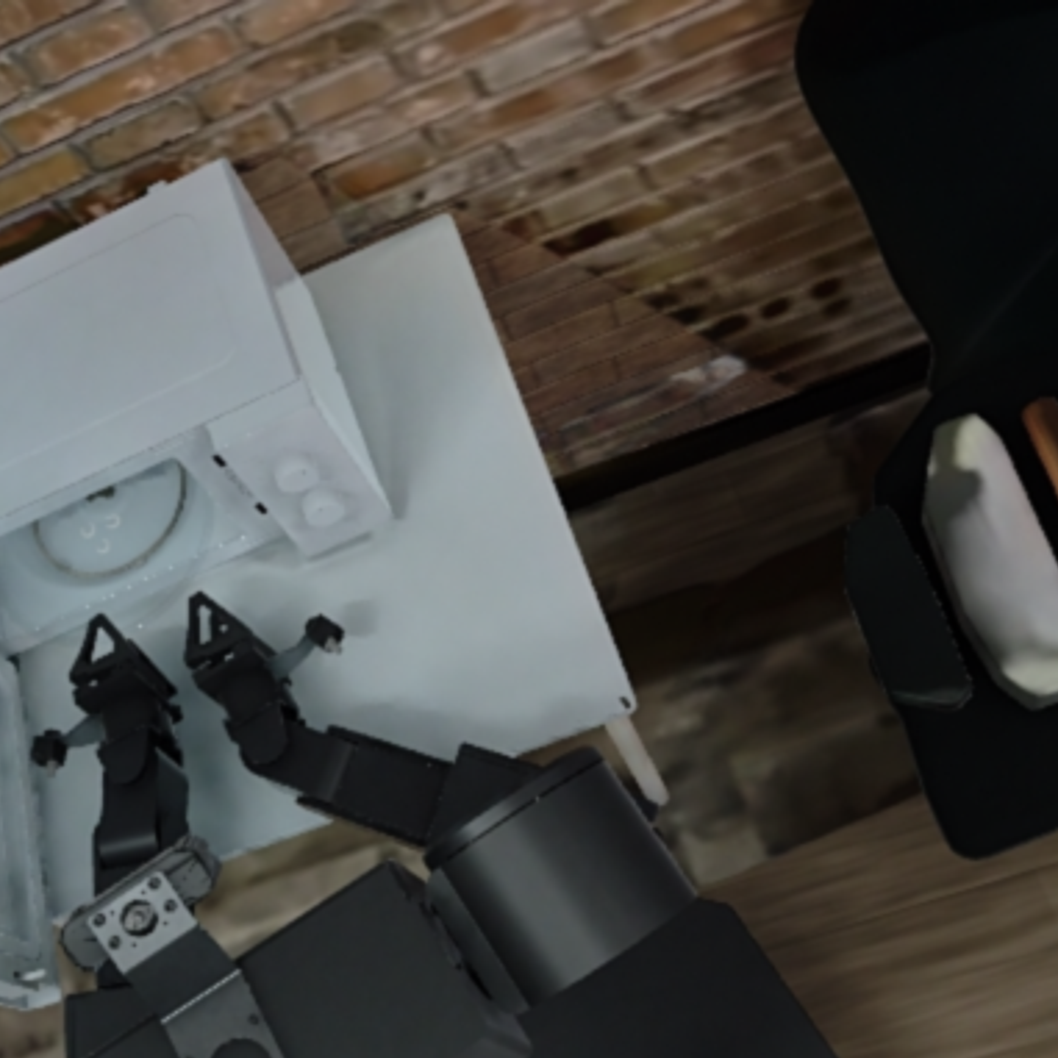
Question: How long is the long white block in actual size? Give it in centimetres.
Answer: 32 cm.

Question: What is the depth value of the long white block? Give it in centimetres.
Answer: 148 cm.

